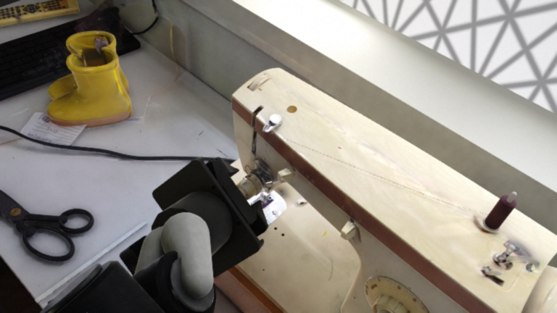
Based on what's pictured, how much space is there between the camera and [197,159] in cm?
43.1

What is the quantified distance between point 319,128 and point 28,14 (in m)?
0.828

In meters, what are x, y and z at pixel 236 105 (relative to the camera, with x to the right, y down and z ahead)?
(-0.045, -0.056, 0.515)

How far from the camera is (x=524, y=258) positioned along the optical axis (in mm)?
396

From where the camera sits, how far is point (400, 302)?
454 millimetres

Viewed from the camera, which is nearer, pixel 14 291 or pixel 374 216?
pixel 374 216

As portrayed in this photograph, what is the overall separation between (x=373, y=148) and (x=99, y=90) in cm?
50.9

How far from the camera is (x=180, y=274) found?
0.335 metres

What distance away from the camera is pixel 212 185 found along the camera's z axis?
1.410 feet

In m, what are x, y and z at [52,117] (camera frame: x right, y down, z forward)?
(-0.383, -0.067, 0.804)

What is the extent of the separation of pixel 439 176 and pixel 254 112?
0.196m

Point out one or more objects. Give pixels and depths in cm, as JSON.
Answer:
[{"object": "yellow boot shaped holder", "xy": [92, 103], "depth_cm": 79.7}, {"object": "black scissors", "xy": [12, 212], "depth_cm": 68.6}, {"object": "thread spool", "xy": [501, 215], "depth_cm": 39.6}, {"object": "black power cord", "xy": [98, 150], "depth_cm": 78.4}, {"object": "yellow remote control", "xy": [14, 13], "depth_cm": 100.4}, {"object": "thin white strip", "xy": [108, 250], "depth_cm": 67.3}]

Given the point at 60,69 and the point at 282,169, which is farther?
the point at 60,69

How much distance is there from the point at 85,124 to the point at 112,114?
0.161 feet

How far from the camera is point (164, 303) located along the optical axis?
318mm

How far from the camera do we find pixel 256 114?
50.5 centimetres

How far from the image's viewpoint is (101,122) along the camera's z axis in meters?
0.826

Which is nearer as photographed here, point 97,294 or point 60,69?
point 97,294
